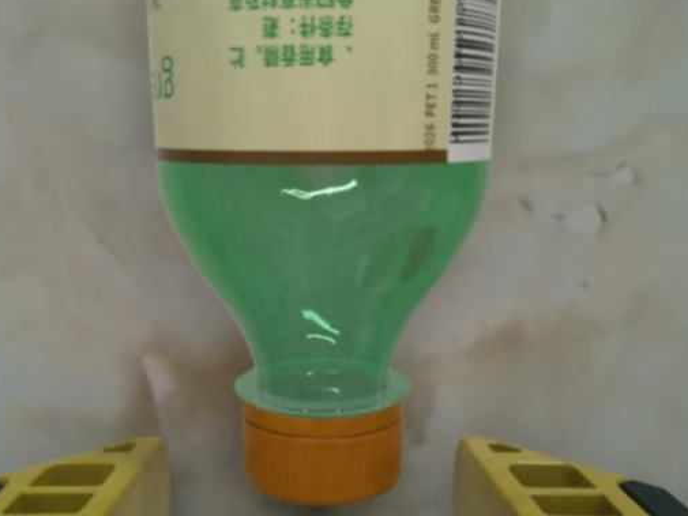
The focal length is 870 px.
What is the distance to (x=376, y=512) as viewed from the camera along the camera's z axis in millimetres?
192

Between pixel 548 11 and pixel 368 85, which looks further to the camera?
pixel 548 11

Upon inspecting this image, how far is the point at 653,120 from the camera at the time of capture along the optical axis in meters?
0.183

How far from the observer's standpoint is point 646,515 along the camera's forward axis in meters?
0.122

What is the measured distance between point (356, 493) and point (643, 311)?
7.9cm

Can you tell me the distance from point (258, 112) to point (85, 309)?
80mm

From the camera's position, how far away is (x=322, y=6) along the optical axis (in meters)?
0.121

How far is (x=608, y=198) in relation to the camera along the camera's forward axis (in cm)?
18.5

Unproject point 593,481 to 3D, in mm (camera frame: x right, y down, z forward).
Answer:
(39, 35, 135)

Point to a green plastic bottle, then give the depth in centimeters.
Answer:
[333,213], 12.7 centimeters

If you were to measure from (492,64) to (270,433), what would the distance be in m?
0.072

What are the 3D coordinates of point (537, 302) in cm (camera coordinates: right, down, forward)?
(4.1, 1.0, 18.7)

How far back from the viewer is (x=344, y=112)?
0.124m

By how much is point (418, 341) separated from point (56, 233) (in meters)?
0.081

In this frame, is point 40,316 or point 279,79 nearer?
point 279,79

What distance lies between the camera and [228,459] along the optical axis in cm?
19.0

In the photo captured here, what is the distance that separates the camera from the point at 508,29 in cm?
18.0
